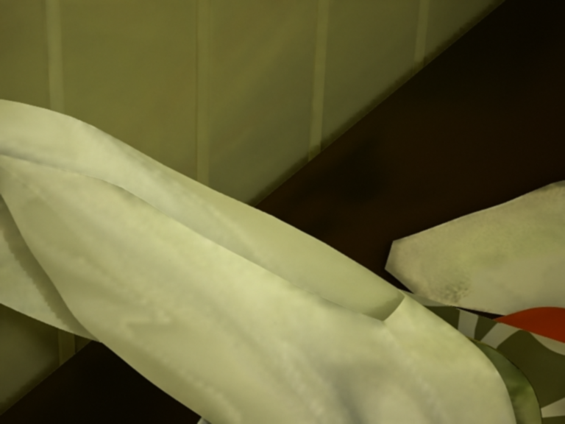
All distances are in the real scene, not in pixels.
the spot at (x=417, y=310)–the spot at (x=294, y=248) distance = 42 mm
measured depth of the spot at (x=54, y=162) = 547 mm
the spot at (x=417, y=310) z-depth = 516 mm
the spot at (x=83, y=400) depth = 722 mm
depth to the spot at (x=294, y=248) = 540 mm
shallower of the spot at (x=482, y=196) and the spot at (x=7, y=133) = The spot at (x=7, y=133)
